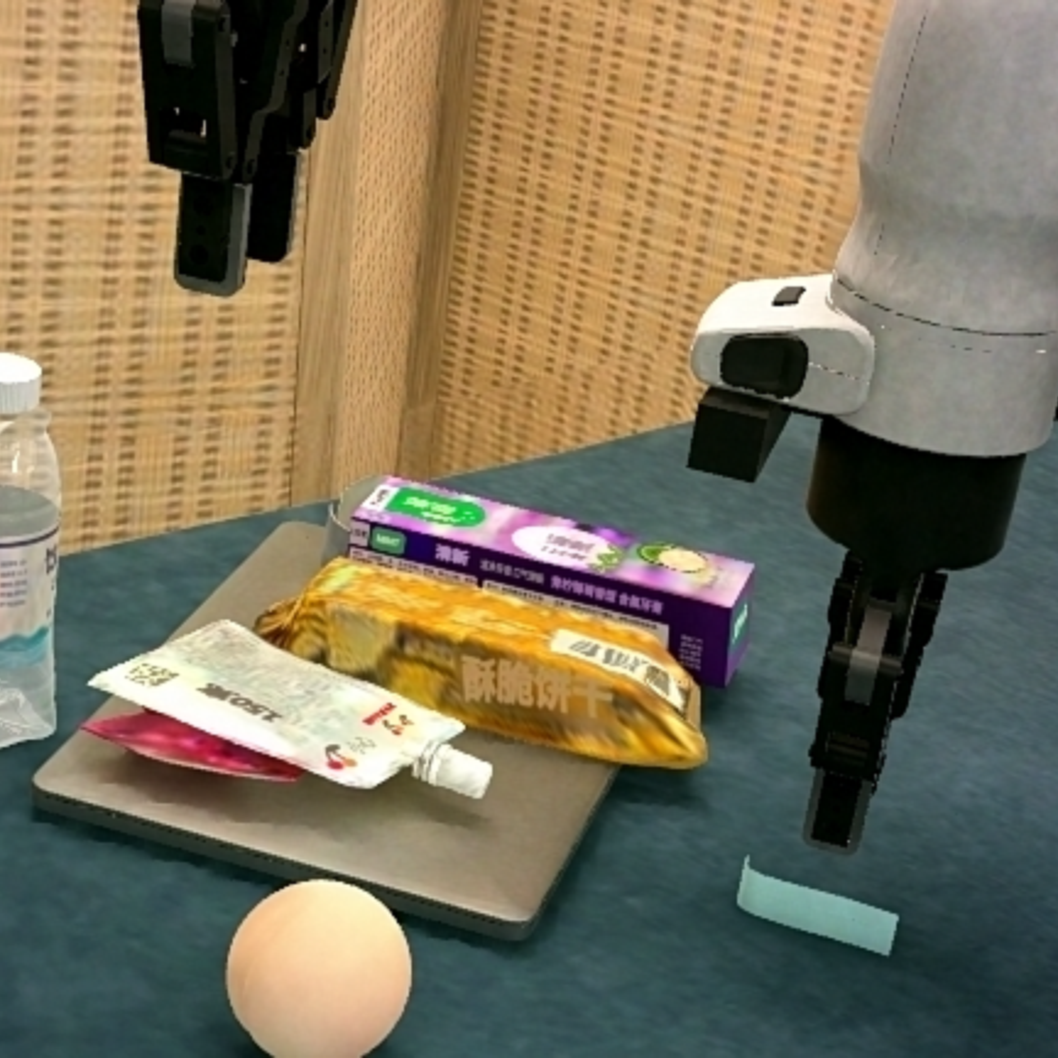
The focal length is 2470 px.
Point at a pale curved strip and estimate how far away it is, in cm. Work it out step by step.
Pixel: (836, 917)
Opposite edges: (742, 881), (891, 941)
Span in the image = √((891 − 742)² + (941 − 881)²) = 161 px
Real span ≈ 6.3 cm
Distance = focal length × real span ÷ span in the image = 2470 × 6.3 ÷ 161 = 96.7 cm
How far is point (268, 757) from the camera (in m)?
0.978
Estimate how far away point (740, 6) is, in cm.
217.2
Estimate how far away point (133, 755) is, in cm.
100.5
